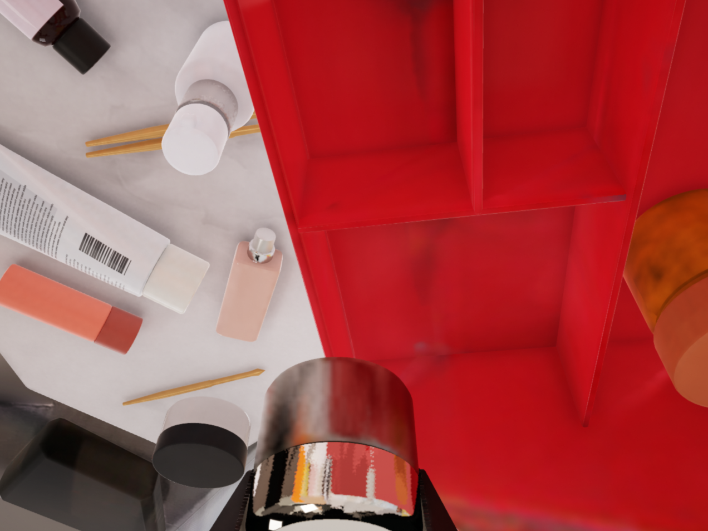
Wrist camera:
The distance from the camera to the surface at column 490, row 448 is 210 mm.
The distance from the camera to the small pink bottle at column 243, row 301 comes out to 402 mm.
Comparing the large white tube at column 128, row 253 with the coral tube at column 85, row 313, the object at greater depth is the coral tube.
